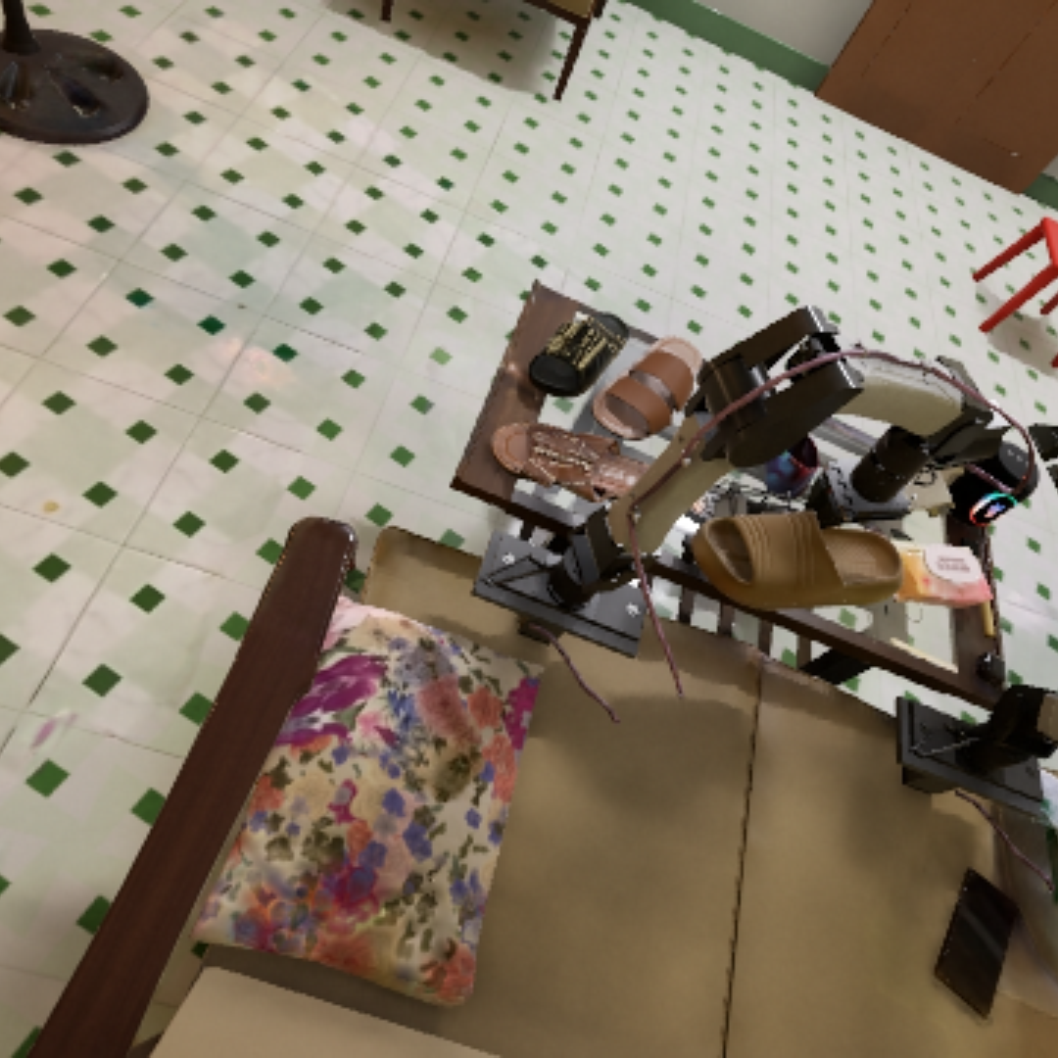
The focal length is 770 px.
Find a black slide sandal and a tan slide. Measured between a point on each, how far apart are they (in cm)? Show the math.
Black slide sandal: at (568, 360), depth ≈ 114.4 cm
Tan slide: at (853, 562), depth ≈ 101.2 cm
Gap in the image plane ≈ 47.2 cm
Depth gap = 114.4 - 101.2 = 13.2 cm
Distance = sqrt(gap in the image plane^2 + depth gap^2) = sqrt(47.2^2 + 13.2^2) = 49.0 cm
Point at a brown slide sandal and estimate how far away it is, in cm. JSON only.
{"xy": [648, 377], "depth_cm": 124.6}
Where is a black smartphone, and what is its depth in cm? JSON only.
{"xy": [977, 921], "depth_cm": 106.0}
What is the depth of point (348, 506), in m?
1.472
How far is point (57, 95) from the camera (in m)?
1.708
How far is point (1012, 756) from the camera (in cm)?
100.8
